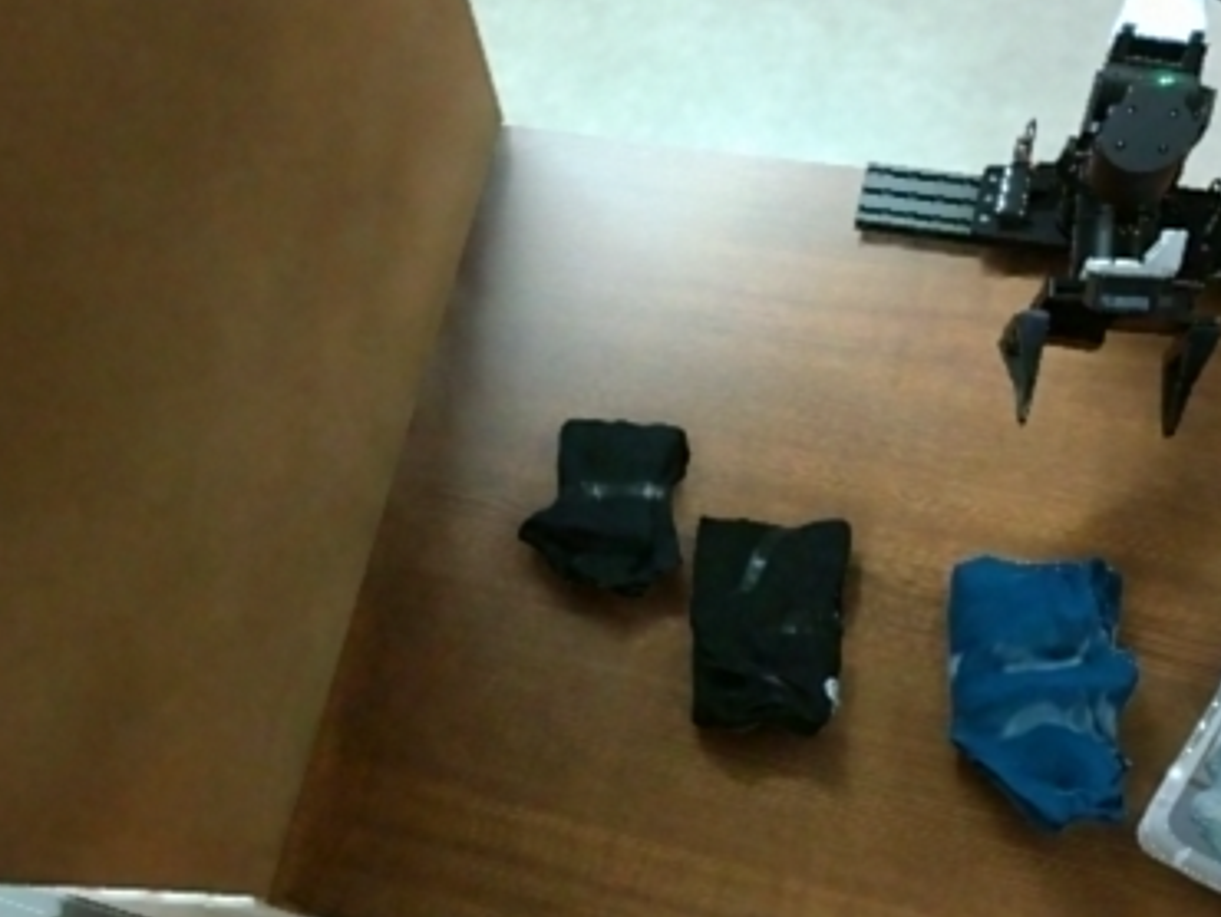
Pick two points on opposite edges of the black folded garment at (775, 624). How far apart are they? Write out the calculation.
Real size ≈ 12.8 cm
Endpoints: (690, 618), (844, 629)
Apparent size = √((844 - 690)² + (629 - 618)²) = 154 px
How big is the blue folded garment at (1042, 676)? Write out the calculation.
Real size ≈ 21.6 cm
Endpoints: (1042, 564), (1042, 833)
Apparent size = 833 - 564 = 269 px
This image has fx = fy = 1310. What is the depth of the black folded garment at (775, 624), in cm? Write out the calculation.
Distance from the camera = focal length · real size / apparent size = 1310 · 12.8 / 154 = 108.9 cm
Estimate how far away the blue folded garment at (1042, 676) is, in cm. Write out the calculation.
Distance from the camera = focal length · real size / apparent size = 1310 · 21.6 / 269 = 105.2 cm
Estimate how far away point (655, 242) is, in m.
1.263
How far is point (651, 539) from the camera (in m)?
1.144
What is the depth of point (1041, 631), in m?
1.029
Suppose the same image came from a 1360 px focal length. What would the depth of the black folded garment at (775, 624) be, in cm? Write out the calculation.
Distance from the camera = focal length · real size / apparent size = 1360 · 12.8 / 154 = 113.0 cm
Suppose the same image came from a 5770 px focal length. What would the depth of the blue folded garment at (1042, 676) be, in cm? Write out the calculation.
Distance from the camera = focal length · real size / apparent size = 5770 · 21.6 / 269 = 463.3 cm
